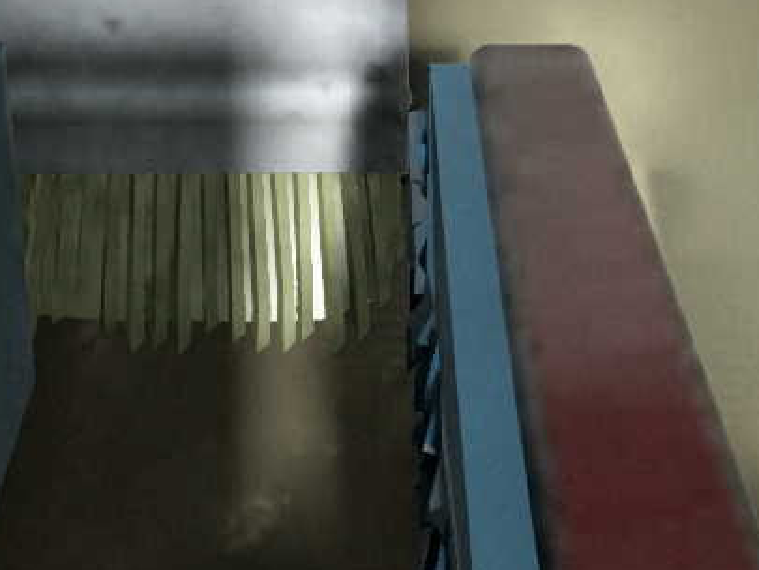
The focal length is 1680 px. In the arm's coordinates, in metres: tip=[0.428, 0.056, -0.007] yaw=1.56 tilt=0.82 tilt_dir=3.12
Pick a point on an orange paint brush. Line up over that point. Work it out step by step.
Orange paint brush: pixel (178, 137)
Going straight down, the gripper lands at: (257, 383)
Gap right in the image ≈ -0.006 m
Gap up in the image ≈ 0.018 m
Image right, in the arm's axes = (cos(yaw), sin(yaw)) = (cos(1.56), sin(1.56)) = (0.011, 1.000)
Image up, in the arm's axes = (-sin(yaw), cos(yaw)) = (-1.000, 0.011)
Move = gap right × image right + gap up × image up = -0.006 × (0.011, 1.000) + 0.018 × (-1.000, 0.011) = (-0.018, -0.006) m
Goal = tip + move = (0.428, 0.056) + (-0.018, -0.006) = (0.410, 0.050) m
Distance to move = √((-0.018)² + (-0.006)²) = 0.019 m
Lined up before moving (within 0.02 m)? 0.019 < 0.02, so yes
